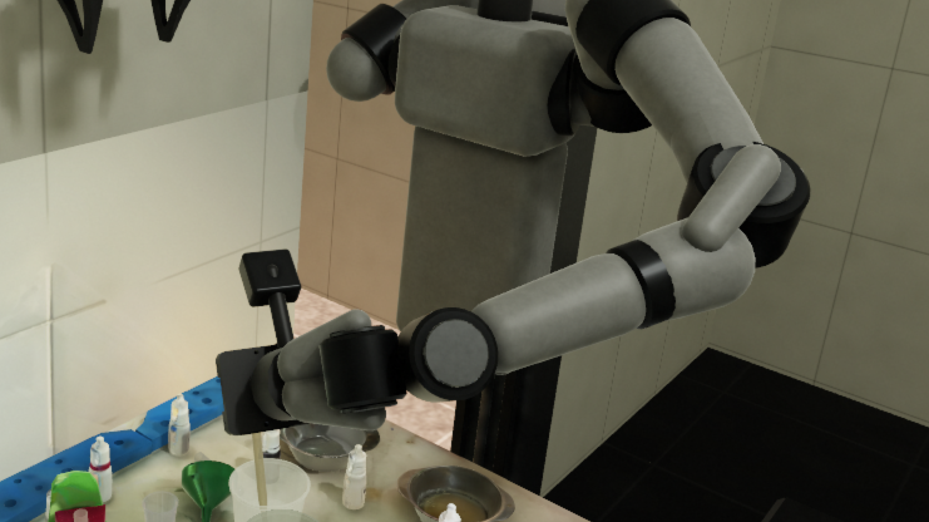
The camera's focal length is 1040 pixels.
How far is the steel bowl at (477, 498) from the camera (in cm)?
97.8
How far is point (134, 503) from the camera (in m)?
0.997
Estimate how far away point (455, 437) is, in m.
1.426
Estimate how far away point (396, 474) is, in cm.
106.7
